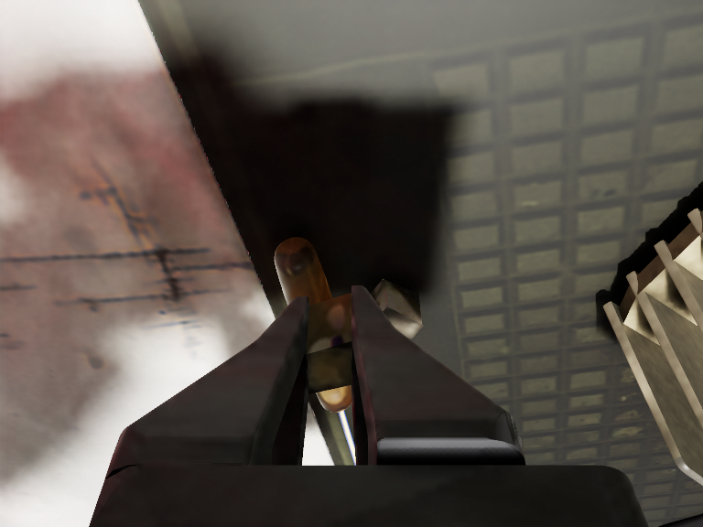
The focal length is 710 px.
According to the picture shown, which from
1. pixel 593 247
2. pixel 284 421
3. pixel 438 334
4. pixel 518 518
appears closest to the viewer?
pixel 518 518

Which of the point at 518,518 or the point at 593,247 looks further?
the point at 593,247

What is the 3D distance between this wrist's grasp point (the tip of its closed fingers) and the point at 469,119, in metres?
0.064

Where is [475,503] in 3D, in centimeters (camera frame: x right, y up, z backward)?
(1.6, -3.1, -9.1)

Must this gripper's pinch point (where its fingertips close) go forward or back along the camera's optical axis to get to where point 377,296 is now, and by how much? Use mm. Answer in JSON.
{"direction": "forward", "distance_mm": 59}

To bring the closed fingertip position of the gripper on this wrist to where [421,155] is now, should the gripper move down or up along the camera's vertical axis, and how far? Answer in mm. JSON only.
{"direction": "up", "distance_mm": 42}

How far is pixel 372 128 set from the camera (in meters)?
0.192

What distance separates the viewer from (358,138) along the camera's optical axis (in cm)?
19.5

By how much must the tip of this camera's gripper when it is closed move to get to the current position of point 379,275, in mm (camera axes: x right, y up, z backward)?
(14, 8, -59)

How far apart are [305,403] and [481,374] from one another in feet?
0.418

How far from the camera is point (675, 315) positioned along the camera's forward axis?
224 mm

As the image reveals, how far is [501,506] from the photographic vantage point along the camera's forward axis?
9.0cm

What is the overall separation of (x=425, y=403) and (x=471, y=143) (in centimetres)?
11.1

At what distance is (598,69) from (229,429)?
5.30 inches

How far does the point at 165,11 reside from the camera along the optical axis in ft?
0.551

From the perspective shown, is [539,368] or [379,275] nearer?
[379,275]

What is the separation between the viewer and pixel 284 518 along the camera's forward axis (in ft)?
0.295

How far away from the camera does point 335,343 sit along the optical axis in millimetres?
161

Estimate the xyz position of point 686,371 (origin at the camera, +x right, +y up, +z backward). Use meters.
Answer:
(0.095, -0.031, -0.203)

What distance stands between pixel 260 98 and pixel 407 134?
0.041 meters

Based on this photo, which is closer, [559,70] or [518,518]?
[518,518]

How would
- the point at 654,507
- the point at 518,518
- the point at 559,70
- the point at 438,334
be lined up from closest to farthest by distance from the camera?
the point at 518,518 < the point at 559,70 < the point at 438,334 < the point at 654,507

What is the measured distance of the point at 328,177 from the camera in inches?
8.03

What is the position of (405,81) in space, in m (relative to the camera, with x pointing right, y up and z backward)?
(0.014, 0.046, -0.182)

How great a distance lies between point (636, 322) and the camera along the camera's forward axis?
0.752 feet

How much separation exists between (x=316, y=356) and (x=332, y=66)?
2.85 inches
